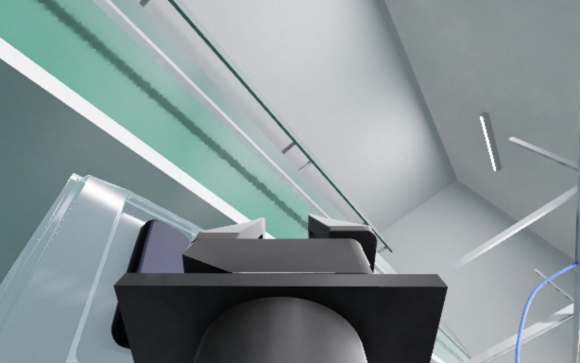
(1) Find the distance between the point at <119, 17> and the camera. [m]
Solution: Approximately 0.592 m
(2) Determine whether the point at <520, 337> is positioned at a distance of less than 0.36 m from the camera. Reply YES or NO.
Solution: NO
(3) Can you tell how much farther the camera is from the point at <192, 77> than from the point at <433, 340>, in m?
Solution: Approximately 0.766 m
